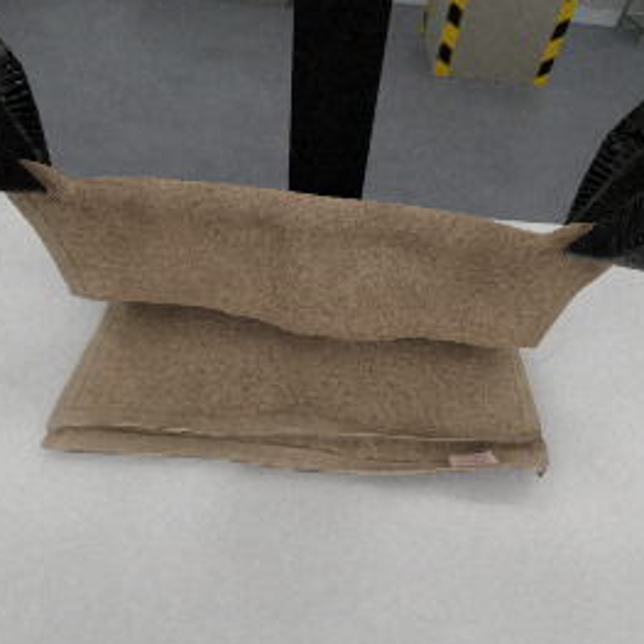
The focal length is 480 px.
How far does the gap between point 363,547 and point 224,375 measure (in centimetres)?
14.9

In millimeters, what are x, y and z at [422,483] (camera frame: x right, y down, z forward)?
(64, 112, 301)

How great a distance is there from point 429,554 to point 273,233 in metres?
0.21

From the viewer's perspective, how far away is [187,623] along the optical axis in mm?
229

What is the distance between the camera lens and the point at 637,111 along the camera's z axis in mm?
234

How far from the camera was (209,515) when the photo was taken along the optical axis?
273 millimetres

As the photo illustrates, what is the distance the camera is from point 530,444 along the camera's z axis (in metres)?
0.32

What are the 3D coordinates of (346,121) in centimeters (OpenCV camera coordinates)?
(3.8, -33.0, 91.4)

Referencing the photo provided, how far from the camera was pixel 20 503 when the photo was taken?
269 mm

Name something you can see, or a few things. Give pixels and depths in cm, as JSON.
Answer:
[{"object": "brown towel", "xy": [424, 356], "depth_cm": 36.4}]

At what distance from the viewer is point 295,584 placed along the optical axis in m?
0.25

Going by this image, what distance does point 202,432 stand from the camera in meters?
0.31

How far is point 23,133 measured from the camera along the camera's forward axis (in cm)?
25.0
